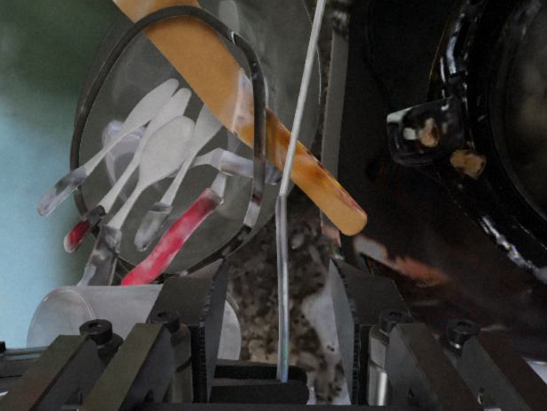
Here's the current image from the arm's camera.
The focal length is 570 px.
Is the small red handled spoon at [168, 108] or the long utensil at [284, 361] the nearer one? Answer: The long utensil is closest.
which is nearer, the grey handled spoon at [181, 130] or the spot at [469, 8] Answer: The spot at [469, 8] is closer to the camera.
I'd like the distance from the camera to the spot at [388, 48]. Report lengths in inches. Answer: I'd say 17.2 in.
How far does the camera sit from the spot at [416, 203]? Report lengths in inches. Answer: About 17.9 in.
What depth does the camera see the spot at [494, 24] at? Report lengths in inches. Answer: 14.6 in or so.
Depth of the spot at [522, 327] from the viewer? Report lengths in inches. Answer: Somewhere near 15.4 in.
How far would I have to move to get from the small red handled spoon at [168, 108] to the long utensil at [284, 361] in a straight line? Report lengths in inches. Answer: They're about 12.1 in apart.
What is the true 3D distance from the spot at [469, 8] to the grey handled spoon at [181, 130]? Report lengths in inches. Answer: Just about 8.5 in.
